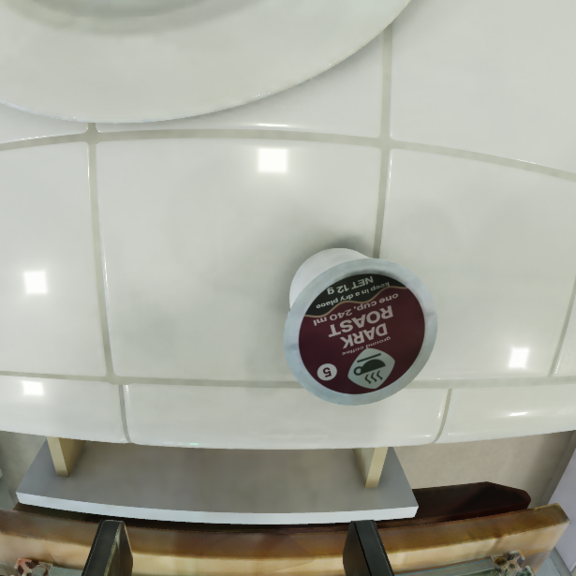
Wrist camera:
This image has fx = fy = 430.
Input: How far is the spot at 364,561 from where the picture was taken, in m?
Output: About 0.104 m
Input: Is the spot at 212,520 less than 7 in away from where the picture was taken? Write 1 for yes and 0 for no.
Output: 0
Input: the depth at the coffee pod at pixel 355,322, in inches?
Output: About 5.1 in
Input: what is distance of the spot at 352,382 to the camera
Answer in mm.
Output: About 137 mm
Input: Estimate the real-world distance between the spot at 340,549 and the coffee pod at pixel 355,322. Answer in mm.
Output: About 291 mm
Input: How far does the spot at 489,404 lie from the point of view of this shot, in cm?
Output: About 20.2 cm
